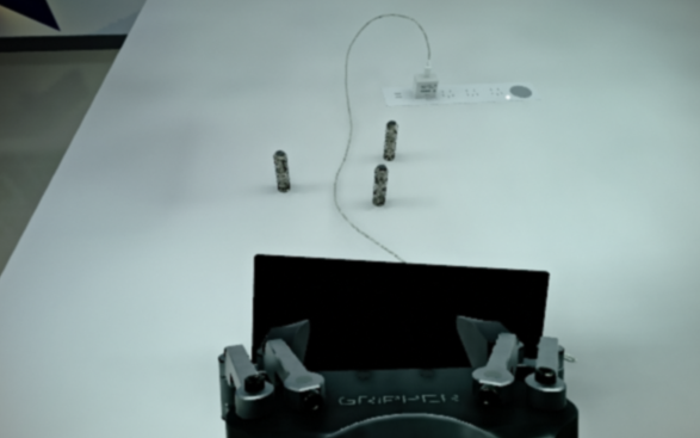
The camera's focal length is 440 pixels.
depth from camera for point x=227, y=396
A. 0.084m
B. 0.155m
B
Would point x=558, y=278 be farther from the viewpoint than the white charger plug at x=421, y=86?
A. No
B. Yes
A
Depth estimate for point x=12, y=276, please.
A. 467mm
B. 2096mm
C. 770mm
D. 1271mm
A
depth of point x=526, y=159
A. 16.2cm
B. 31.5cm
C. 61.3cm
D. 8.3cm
C
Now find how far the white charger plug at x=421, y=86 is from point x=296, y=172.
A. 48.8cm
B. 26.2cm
B
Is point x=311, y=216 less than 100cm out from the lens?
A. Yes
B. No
A
